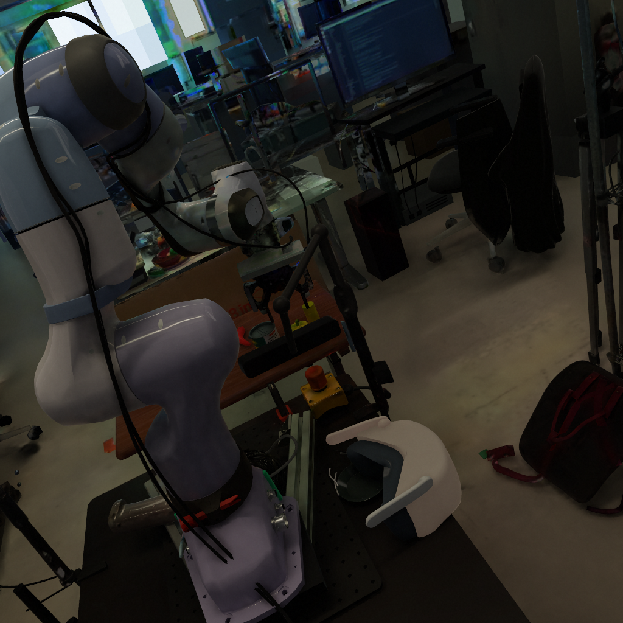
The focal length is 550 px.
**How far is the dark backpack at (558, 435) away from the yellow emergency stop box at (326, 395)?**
2.9 feet.

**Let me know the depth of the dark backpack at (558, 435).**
5.1 feet.

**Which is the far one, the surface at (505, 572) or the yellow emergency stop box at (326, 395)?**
The surface at (505, 572).

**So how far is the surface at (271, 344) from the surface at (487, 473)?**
3.7 feet.

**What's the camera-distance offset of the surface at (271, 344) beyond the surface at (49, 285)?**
0.9 feet.

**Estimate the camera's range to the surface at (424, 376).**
7.3 feet.

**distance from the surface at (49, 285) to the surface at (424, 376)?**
5.9 feet.

